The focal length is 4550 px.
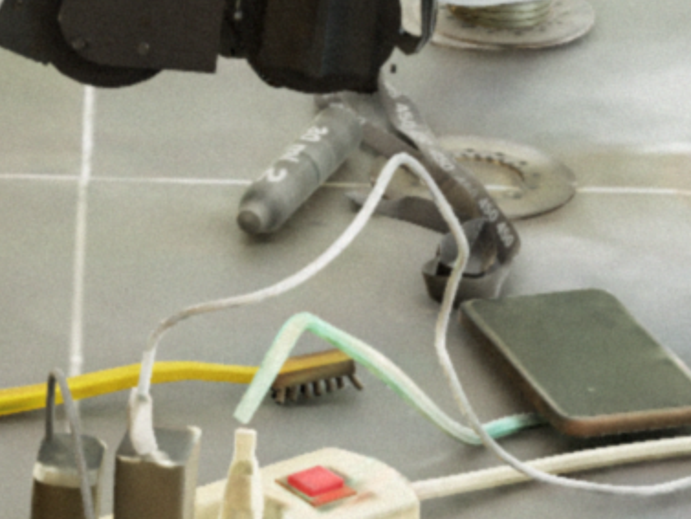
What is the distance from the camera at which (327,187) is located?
219.9 cm

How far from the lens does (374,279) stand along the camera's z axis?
2.10m

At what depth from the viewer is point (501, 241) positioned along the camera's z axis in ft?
7.01

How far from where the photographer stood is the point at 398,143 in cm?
223.2

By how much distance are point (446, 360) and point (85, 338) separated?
0.23m

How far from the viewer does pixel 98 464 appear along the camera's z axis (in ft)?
5.75

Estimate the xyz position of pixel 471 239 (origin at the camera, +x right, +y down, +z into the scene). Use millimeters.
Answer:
(59, -9, 2131)

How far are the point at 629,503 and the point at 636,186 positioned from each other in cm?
33.4

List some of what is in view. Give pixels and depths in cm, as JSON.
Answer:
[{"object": "flat black slab", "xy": [600, 376], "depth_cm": 198.5}, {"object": "thin white cable", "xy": [341, 241], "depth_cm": 174.2}, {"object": "grey cable", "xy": [72, 417], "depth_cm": 169.1}]

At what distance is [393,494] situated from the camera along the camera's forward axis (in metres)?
1.85

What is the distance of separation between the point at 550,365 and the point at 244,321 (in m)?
0.15

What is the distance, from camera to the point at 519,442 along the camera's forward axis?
1.96 m

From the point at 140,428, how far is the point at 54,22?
255 millimetres

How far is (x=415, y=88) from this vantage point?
231.7 cm

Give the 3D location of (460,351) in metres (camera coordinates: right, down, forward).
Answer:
(0.052, 0.041, 2.040)
